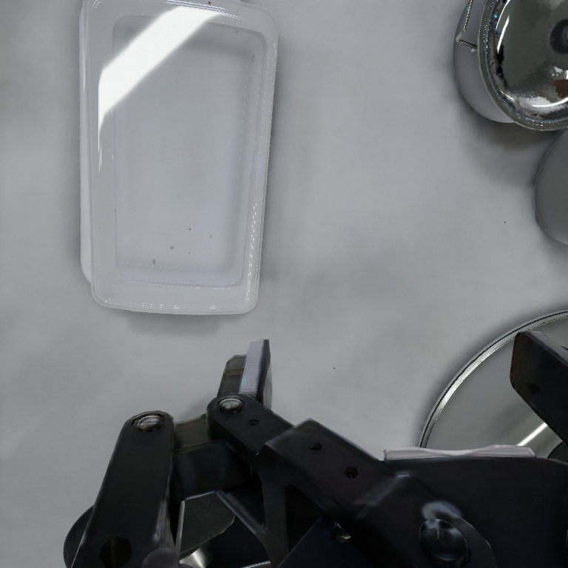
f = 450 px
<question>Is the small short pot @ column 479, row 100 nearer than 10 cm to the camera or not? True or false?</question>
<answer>false</answer>
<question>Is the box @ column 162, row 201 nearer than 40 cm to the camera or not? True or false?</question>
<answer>true</answer>
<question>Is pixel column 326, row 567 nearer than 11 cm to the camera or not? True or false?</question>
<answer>true</answer>
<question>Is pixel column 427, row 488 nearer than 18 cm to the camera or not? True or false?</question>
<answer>true</answer>
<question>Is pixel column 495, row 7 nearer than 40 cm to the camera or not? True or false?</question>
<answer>true</answer>
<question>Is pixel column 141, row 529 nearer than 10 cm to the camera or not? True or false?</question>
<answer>true</answer>
